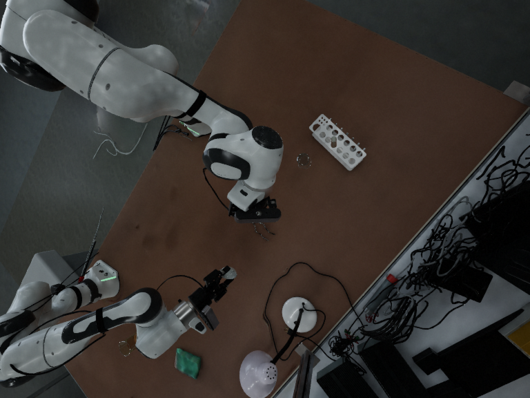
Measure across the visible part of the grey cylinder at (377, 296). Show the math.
Actual span: about 17.2 cm
Edges: (365, 312), (394, 276)
Span in pixels = sqrt((394 - 365)^2 + (312 - 276)^2) = 46 px
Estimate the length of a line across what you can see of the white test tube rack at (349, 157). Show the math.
Actual span: about 21.9 cm
Edges: (316, 120), (360, 162)
Span in pixels = sqrt((360 - 316)^2 + (162 - 120)^2) = 61 px
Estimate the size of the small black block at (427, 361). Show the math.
Actual span: about 7.9 cm
Edges: (418, 367), (438, 355)
Span in pixels = sqrt((438 - 418)^2 + (367 - 355)^2) = 23 px
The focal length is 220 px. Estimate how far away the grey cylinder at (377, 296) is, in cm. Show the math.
Depth = focal length * actual span / span in pixels = 220 * 17.2 / 46 = 82.3 cm
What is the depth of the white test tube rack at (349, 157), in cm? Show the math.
Depth = focal length * actual span / span in pixels = 220 * 21.9 / 61 = 79.0 cm
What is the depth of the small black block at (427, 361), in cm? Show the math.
Depth = focal length * actual span / span in pixels = 220 * 7.9 / 23 = 75.6 cm
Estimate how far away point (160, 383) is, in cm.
116.2
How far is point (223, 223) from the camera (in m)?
1.047
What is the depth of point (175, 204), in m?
1.127
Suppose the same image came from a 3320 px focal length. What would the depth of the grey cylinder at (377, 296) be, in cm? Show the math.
Depth = focal length * actual span / span in pixels = 3320 * 17.2 / 46 = 1241.4 cm
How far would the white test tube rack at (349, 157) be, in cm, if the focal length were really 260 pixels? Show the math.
Depth = focal length * actual span / span in pixels = 260 * 21.9 / 61 = 93.3 cm
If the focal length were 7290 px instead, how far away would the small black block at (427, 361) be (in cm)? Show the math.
Depth = focal length * actual span / span in pixels = 7290 * 7.9 / 23 = 2504.0 cm
